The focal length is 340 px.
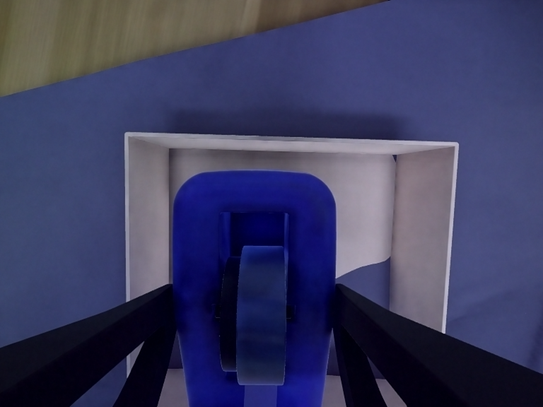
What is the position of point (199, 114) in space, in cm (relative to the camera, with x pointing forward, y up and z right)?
(21.4, 5.6, -4.6)

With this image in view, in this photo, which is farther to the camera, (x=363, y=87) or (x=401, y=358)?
(x=363, y=87)

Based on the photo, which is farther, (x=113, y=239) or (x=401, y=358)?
(x=113, y=239)

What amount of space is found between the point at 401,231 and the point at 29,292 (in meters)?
0.240

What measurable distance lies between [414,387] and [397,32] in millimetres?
213

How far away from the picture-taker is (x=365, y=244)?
224 mm

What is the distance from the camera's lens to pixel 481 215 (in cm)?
22.4

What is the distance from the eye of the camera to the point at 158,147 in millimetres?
192

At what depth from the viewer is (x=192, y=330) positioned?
11.0cm

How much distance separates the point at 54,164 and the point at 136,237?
3.94 inches

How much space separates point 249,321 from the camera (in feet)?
0.288

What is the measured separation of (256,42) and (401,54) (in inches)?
3.56

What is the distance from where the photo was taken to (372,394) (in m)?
0.091

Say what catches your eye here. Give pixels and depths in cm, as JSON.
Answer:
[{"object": "tape roll", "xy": [253, 335], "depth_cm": 8.7}]

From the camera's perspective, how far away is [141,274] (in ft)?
0.555

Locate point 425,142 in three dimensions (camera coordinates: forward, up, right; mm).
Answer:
(154, 28, 70)

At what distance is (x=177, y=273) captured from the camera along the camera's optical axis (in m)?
0.104
